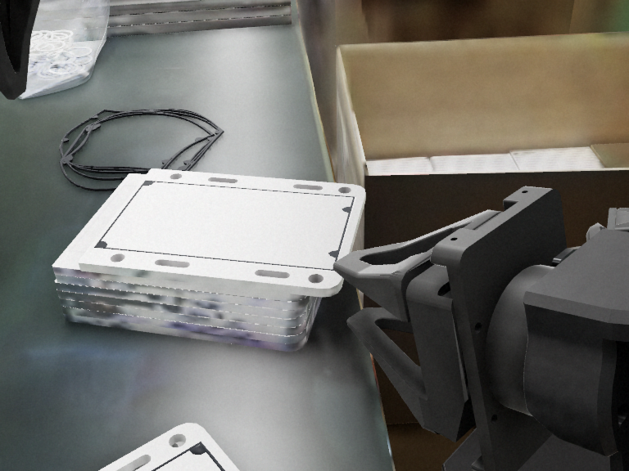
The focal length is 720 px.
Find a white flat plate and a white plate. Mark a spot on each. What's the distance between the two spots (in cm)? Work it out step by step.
White flat plate: at (221, 221), depth ≈ 41.8 cm
White plate: at (161, 290), depth ≈ 38.9 cm
Gap in the image plane ≈ 4.8 cm
Depth gap = 41.8 − 38.9 = 2.9 cm
Straight-line distance = √(gap in the image plane² + depth gap²) = √(4.8² + 2.9²) = 5.6 cm
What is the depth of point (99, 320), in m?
0.41
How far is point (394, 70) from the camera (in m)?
1.18
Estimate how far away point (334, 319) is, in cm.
41.4
